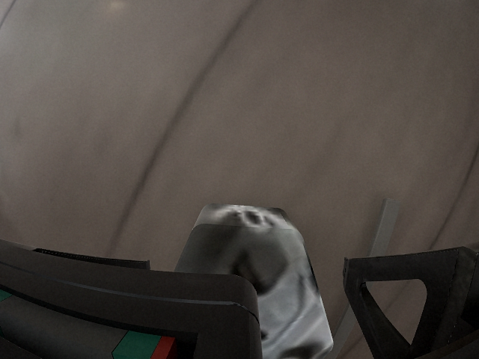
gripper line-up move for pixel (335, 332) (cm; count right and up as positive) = 5, -5
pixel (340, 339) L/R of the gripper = right
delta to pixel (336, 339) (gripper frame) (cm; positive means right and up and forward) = 6, -5, 1
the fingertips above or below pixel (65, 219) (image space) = below
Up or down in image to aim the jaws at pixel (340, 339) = down
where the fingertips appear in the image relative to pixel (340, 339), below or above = above
